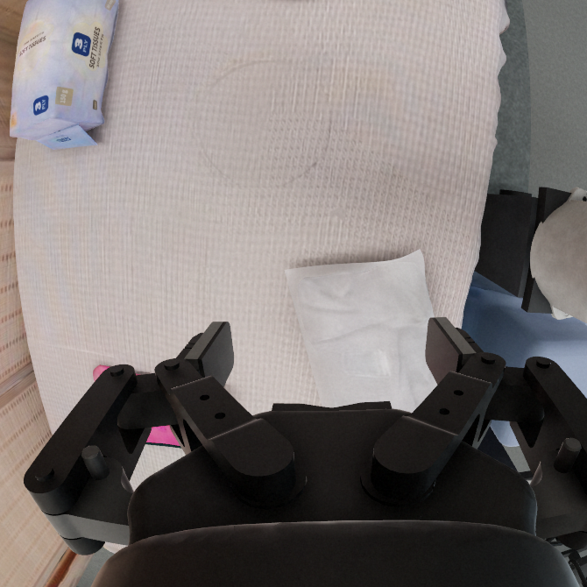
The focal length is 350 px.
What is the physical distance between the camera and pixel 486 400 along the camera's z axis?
3.09 inches

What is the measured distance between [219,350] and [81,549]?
88mm

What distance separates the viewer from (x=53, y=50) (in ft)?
0.88

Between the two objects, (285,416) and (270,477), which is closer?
(270,477)

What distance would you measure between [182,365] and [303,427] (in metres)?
0.05

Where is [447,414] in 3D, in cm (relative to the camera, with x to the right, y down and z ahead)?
(3.3, 2.7, 6.8)

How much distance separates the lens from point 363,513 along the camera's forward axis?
5.2 centimetres

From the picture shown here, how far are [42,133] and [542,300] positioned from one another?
0.71m

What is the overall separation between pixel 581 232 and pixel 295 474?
41.7cm

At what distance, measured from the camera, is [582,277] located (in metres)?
0.29

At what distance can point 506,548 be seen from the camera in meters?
0.02

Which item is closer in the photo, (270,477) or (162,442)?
(270,477)

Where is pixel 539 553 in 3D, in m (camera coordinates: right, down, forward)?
(0.025, 0.027, 0.022)

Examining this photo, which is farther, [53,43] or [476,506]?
[53,43]

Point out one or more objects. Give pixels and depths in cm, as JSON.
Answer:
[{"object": "light blue tissue pack", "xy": [48, 47], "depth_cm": 26.4}]

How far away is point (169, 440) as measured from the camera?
52.2 centimetres

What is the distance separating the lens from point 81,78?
315mm

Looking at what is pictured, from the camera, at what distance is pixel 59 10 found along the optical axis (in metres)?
0.25
